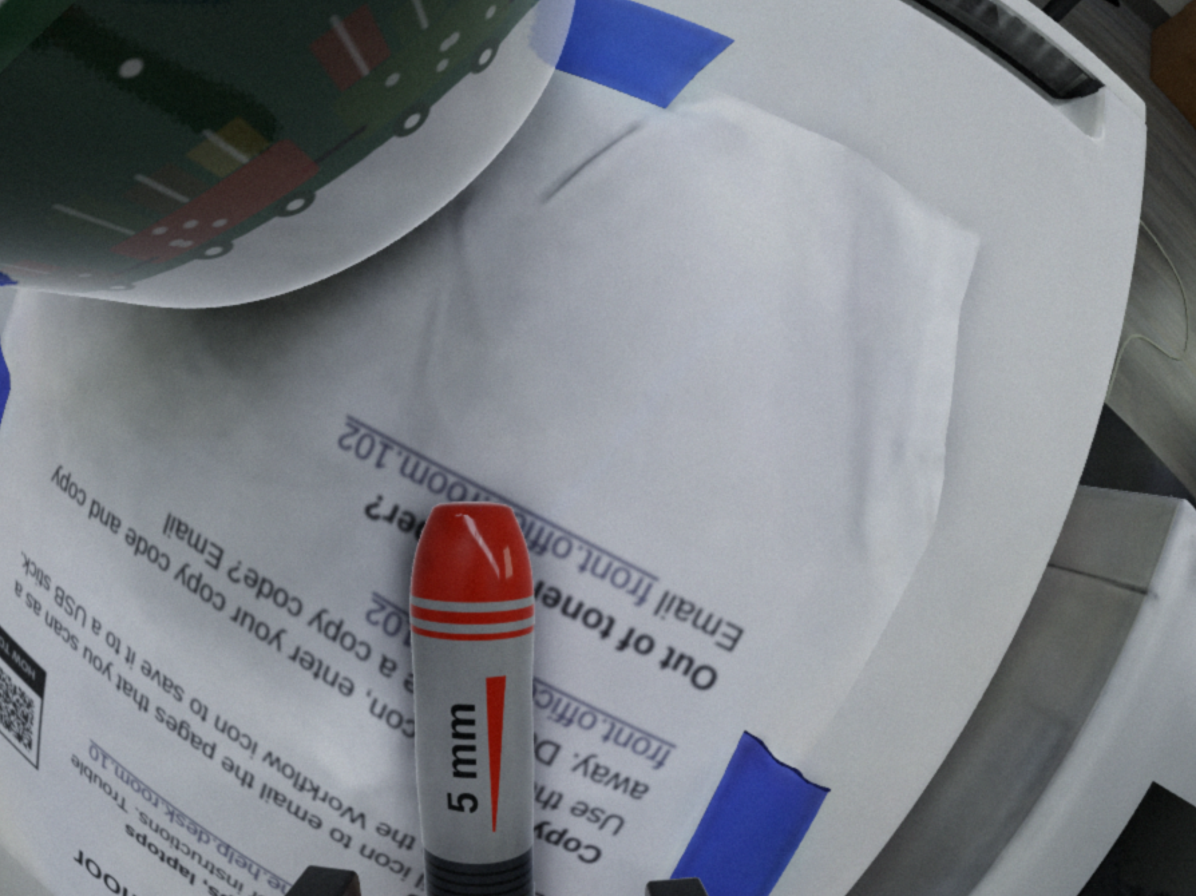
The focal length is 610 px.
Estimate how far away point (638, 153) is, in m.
0.10
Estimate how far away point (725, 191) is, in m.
0.10
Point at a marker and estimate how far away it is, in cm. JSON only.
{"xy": [456, 556], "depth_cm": 9.2}
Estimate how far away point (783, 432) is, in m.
0.10
